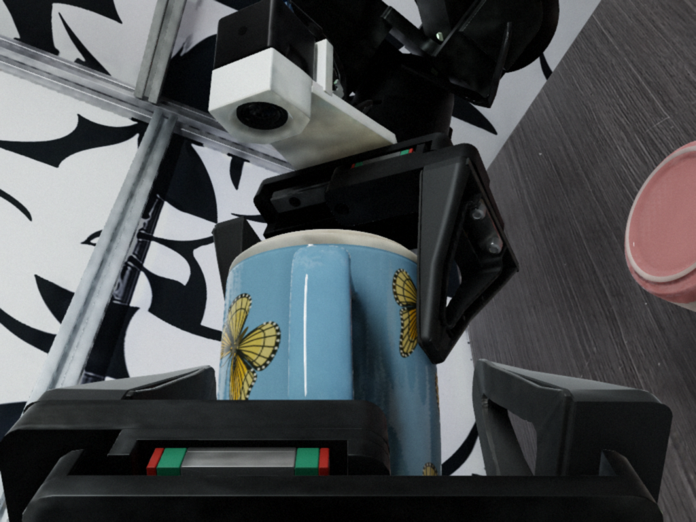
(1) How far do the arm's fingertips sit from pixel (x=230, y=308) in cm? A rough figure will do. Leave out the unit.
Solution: 7
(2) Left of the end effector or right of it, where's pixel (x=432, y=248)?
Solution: right
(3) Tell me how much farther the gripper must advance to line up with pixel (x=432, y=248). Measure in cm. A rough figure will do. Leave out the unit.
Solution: 7
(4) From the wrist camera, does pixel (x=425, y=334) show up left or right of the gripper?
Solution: right
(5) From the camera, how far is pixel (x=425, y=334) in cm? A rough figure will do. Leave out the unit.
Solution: 26
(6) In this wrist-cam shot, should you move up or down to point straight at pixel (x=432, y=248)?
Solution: up
